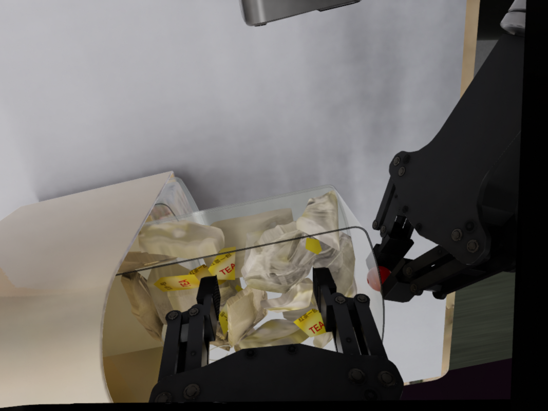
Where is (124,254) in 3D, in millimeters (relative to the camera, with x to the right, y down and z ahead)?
(-81, 26, 165)

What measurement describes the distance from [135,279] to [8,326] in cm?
7.9

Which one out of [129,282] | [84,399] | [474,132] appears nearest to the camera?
[84,399]

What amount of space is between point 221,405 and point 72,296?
6.22 inches

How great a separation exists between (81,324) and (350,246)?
0.537 feet

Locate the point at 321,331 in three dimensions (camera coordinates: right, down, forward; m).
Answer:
(0.033, 0.089, 0.222)

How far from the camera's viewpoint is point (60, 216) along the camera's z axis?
9.31 inches

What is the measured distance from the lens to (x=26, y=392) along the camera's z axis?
127 millimetres

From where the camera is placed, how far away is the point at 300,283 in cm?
21.9

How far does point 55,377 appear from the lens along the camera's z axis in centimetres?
12.7

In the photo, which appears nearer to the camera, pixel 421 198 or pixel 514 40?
pixel 514 40

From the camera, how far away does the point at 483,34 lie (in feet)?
1.407

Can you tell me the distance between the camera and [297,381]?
11.3cm

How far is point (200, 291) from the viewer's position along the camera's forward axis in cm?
16.2

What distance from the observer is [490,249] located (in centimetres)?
15.3

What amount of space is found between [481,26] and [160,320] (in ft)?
1.665

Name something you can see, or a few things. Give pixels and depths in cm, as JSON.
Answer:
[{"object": "tea bag", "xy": [248, 302], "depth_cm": 21.9}]
